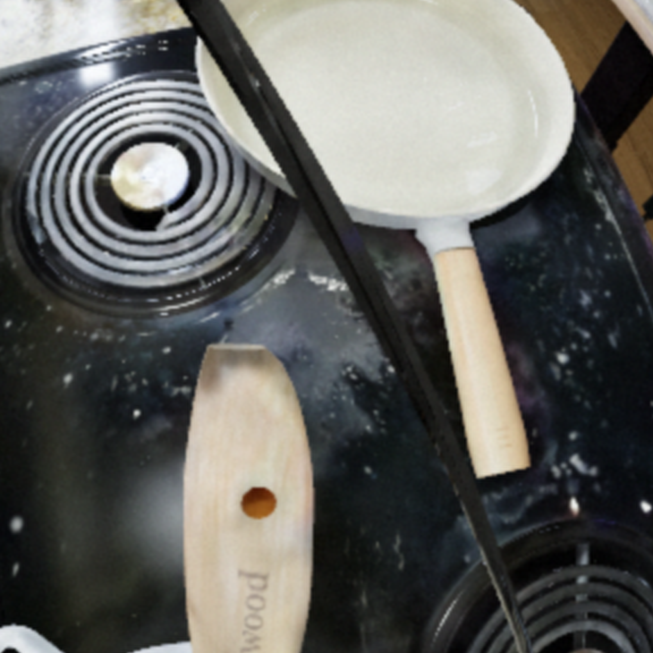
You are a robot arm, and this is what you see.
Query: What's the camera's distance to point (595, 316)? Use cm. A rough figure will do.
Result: ~43 centimeters
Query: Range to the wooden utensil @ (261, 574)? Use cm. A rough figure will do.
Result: ~9 centimeters
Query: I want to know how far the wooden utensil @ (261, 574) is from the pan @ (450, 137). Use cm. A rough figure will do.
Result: ~41 centimeters
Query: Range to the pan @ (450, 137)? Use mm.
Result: ~442 millimeters
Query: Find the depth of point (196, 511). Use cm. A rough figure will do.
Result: ~9 centimeters
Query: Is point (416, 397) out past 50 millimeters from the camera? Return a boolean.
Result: True
